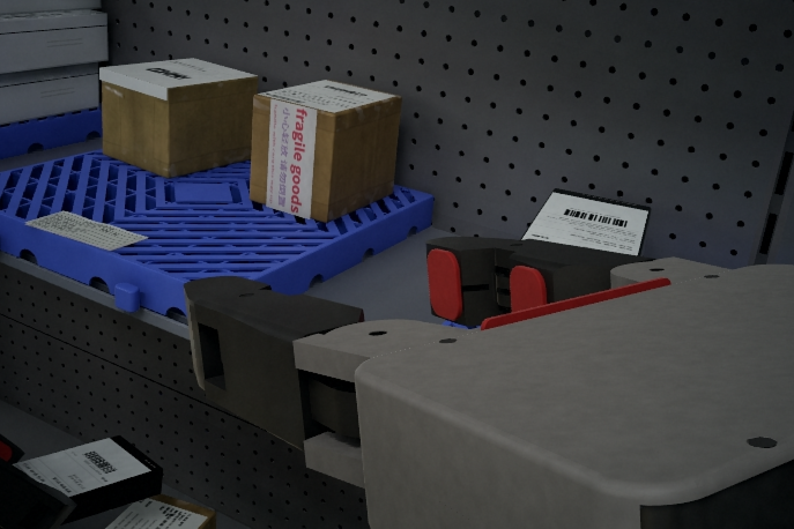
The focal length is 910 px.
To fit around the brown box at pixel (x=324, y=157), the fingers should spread 13 centimetres.
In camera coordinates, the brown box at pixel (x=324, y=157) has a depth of 72 centimetres.
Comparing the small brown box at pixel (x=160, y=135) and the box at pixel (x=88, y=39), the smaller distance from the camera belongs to the small brown box.
